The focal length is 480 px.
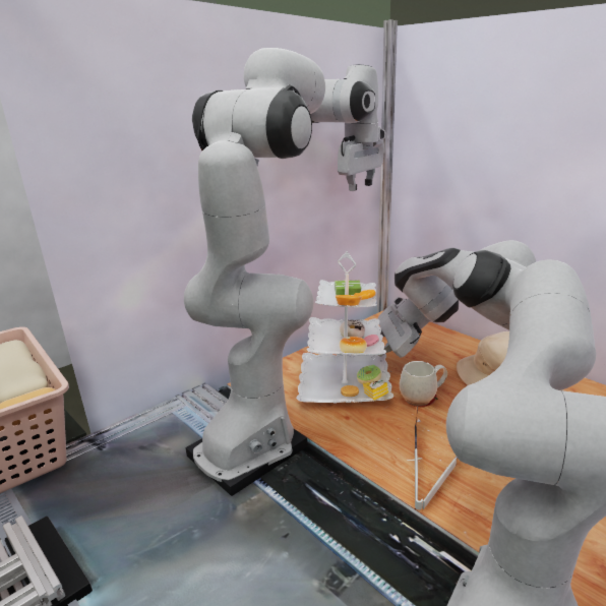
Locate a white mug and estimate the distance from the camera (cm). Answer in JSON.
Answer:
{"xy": [416, 378], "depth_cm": 115.6}

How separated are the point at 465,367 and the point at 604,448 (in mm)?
852

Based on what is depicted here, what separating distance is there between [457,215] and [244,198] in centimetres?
84.7

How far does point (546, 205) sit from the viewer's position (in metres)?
1.22

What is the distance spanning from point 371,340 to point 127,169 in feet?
2.25

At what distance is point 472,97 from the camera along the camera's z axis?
4.257ft

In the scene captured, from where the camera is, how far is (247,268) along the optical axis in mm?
1345

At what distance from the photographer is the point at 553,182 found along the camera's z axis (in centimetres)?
119.2

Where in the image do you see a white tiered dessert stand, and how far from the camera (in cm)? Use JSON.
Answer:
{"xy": [317, 378], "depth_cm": 132.9}

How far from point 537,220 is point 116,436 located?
3.914 ft

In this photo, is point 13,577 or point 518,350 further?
point 13,577

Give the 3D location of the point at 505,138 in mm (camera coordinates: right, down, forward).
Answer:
(552, -442, 1257)

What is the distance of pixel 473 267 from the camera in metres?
0.78

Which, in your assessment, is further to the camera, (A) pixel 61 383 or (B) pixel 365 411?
(B) pixel 365 411

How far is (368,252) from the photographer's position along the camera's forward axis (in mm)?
1657

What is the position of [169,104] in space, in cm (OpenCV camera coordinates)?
(-28.0, -42.9, 108.8)

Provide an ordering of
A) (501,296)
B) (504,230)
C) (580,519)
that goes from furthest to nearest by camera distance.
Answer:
1. (504,230)
2. (501,296)
3. (580,519)

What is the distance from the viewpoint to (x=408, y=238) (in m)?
1.61

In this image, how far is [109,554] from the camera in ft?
2.83
